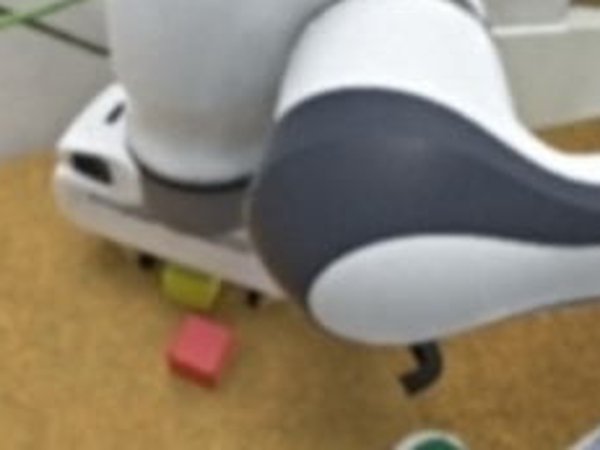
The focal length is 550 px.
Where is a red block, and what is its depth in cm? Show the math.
Pixel: (209, 349)
Endpoints: (174, 339), (227, 363)
Span in the image = √((227 − 174)² + (363 − 339)²) = 58 px
Real span ≈ 3.9 cm
Depth = focal length × real span ÷ span in the image = 550 × 3.9 ÷ 58 = 37.0 cm
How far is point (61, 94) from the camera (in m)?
0.456
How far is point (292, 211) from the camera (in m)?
0.157
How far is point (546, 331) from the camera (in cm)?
65.2
